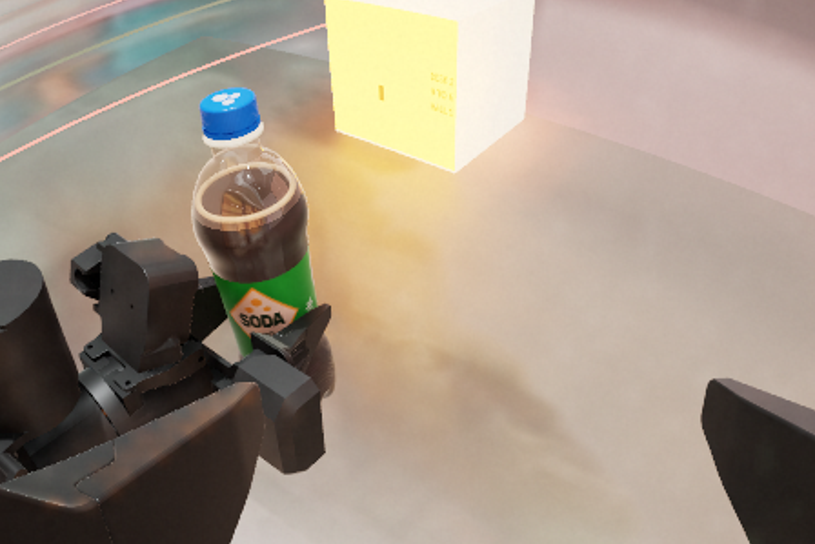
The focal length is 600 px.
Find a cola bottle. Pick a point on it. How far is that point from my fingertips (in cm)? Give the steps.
Where the fingertips would meet: at (489, 412), depth ≈ 11.1 cm
Cola bottle: at (253, 206), depth ≈ 29.4 cm
Ahead = object depth - fingertip depth = 29.4 - 11.1 = 18.3 cm
Right of the fingertips ≈ -10.8 cm
Down from the fingertips ≈ -6.1 cm
Straight-line distance = √(ahead² + right² + down²) = √(18.3² + (-10.8)² + (-6.1)²) = 22.1 cm
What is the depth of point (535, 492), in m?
1.303
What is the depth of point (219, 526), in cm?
8.6
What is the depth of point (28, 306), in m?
0.200
